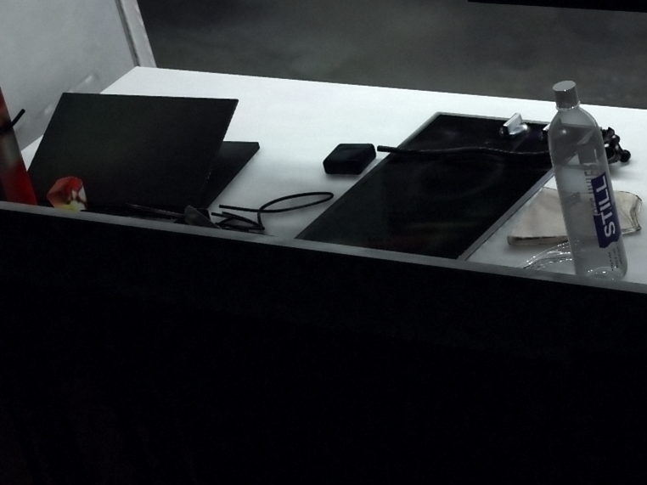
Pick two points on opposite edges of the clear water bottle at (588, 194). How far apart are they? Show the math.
Real size ≈ 7.2 cm
Endpoints: (559, 201), (612, 190)
Apparent size = √((612 - 559)² + (201 - 190)²) = 54 px
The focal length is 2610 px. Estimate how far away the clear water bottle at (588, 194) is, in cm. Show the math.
Depth = focal length × real size / apparent size = 2610 × 7.2 / 54 = 348.0 cm
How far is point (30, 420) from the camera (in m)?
4.193
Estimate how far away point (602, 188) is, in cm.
346.3
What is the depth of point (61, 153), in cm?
414.9
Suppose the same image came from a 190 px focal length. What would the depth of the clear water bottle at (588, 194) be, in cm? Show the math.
Depth = focal length × real size / apparent size = 190 × 7.2 / 54 = 25.3 cm
